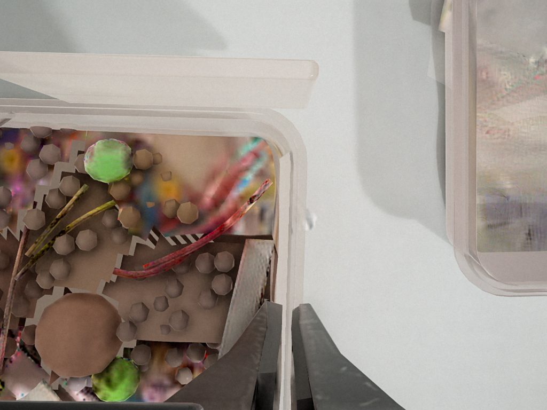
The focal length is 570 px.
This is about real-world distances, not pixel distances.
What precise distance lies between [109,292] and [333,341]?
7.5cm

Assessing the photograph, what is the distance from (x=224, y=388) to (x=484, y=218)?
10.9 centimetres

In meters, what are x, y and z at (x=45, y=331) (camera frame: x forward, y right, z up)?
(0.153, -0.061, -0.034)

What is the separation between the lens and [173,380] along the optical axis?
0.537ft

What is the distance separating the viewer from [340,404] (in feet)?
0.27

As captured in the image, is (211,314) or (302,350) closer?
(302,350)

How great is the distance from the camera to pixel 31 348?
16.3 centimetres

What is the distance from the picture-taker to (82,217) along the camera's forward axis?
15.5 cm

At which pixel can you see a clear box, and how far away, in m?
(517, 269), 0.152 m

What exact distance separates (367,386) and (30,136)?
4.59 inches

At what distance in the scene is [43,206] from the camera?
0.16m

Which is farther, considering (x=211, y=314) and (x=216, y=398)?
(x=211, y=314)

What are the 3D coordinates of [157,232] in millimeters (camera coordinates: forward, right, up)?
(169, -35, -8)

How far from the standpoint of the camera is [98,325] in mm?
154

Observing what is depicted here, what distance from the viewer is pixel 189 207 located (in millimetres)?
149

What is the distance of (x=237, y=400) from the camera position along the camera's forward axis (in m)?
0.08

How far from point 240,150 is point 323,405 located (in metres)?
0.09

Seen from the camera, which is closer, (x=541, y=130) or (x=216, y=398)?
(x=216, y=398)
